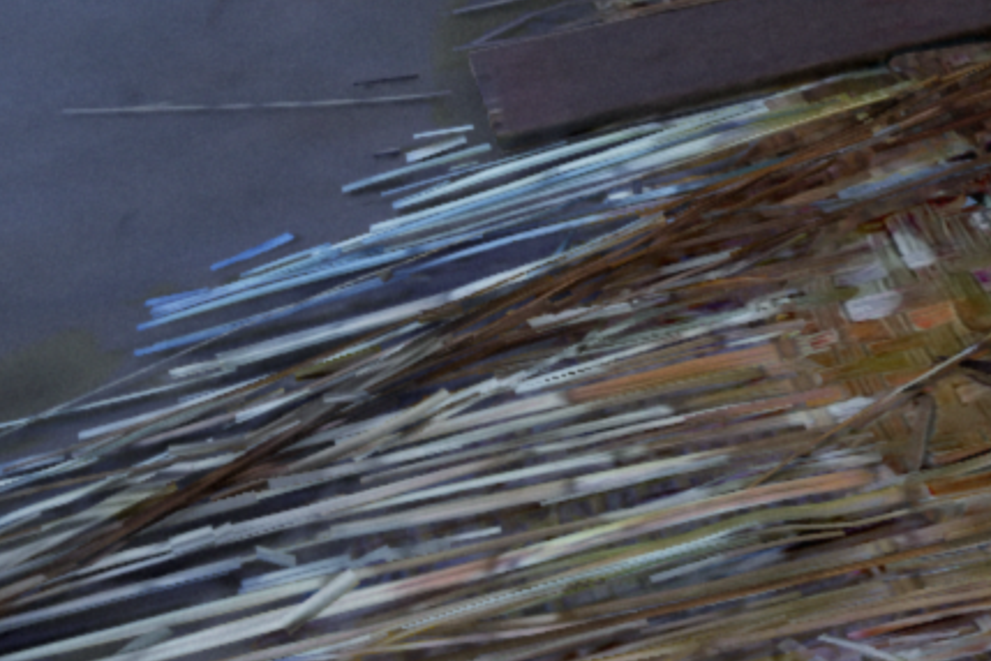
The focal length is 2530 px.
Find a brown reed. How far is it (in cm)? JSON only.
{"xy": [109, 537], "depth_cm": 181.1}
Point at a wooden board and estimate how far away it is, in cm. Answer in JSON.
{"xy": [631, 56], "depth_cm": 229.5}
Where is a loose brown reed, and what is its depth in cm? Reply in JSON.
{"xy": [333, 421], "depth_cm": 189.7}
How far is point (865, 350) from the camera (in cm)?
193.6
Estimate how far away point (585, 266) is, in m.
2.019
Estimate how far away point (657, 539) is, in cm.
176.4
